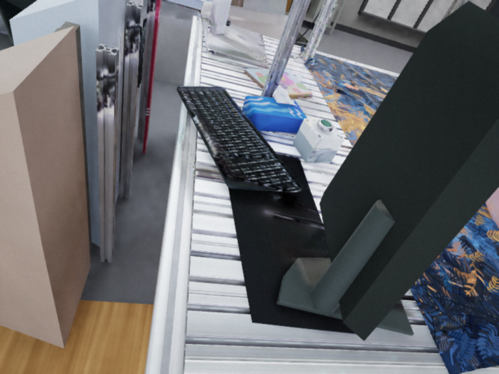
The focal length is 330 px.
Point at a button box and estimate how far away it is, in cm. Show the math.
Location: (321, 137)
Endpoints: (307, 162), (328, 120)
Size in pixels = sqrt((328 - 307)^2 + (162 - 120)^2) = 47 px
True size ≈ 10.3 cm
Distance from the camera = focal length * true size / size in pixels = 330 * 10.3 / 47 = 72.3 cm
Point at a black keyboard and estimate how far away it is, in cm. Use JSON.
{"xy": [240, 169], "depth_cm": 59.3}
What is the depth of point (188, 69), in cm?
87.5
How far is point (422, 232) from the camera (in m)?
0.32
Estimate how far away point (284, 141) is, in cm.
75.3
